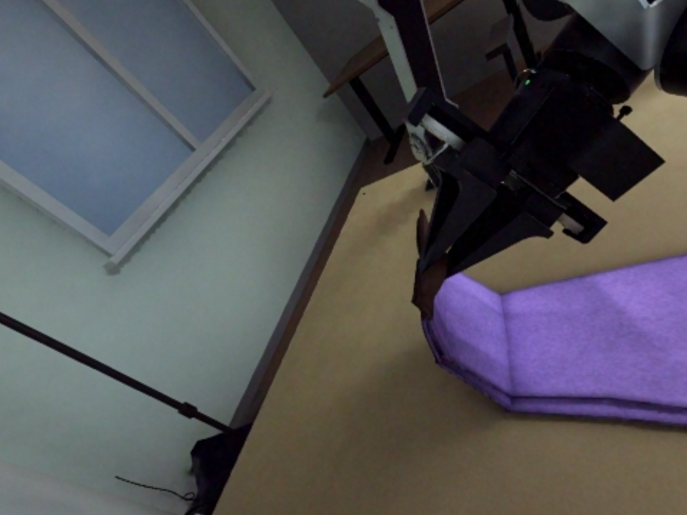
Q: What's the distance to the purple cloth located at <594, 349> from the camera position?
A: Approximately 290mm
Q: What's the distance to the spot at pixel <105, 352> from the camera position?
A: Approximately 1425mm
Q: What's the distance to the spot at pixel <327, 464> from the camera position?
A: Approximately 390mm
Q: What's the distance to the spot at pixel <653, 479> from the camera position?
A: Approximately 226mm
